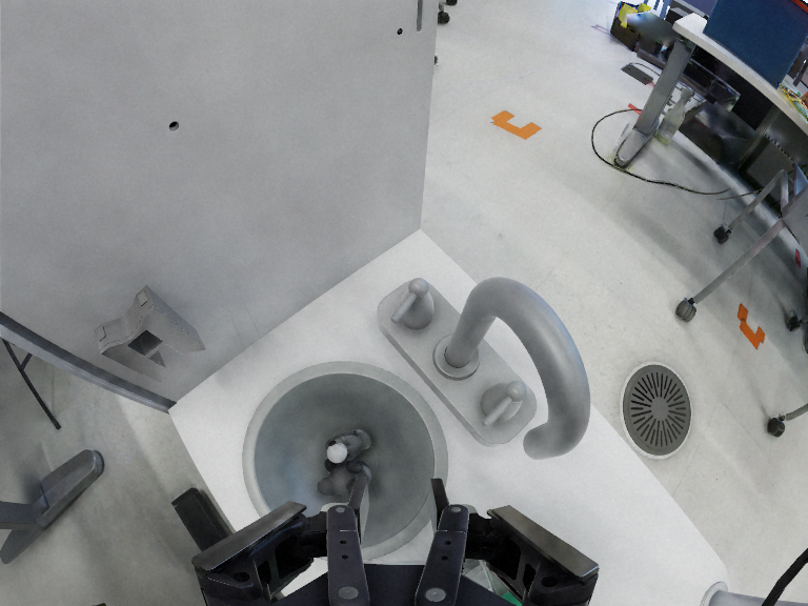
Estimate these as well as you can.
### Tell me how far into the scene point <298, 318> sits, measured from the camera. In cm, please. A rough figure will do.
approx. 32 centimetres

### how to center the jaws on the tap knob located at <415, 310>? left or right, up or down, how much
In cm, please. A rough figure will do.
right: 1 centimetre, up: 10 centimetres

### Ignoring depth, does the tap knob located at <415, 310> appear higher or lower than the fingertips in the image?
higher

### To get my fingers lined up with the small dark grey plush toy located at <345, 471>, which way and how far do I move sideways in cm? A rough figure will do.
left: 5 centimetres

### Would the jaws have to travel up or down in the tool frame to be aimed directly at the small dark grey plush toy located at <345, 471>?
down

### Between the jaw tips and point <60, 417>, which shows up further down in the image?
the jaw tips

